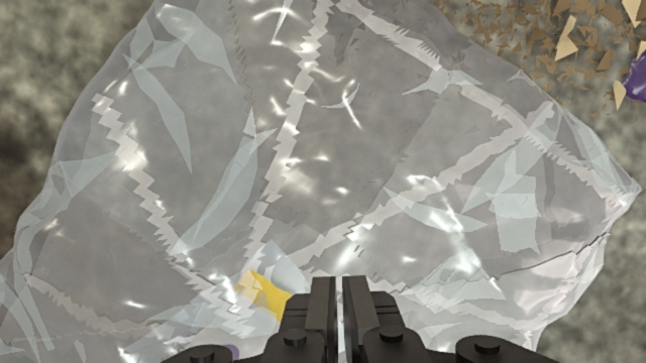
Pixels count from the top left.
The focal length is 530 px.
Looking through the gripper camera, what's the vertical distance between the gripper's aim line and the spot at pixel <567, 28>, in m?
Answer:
0.097 up
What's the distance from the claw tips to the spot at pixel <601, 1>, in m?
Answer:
0.254
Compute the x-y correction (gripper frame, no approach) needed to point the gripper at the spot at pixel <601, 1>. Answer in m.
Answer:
0.150 right, then 0.112 up
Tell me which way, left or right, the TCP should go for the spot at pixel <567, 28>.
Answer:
right
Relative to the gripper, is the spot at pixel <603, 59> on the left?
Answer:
No
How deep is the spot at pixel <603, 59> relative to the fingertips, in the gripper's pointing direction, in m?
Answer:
0.167
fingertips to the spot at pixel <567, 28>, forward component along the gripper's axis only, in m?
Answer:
0.167
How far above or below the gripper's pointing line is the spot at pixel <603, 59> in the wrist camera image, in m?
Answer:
0.080 up
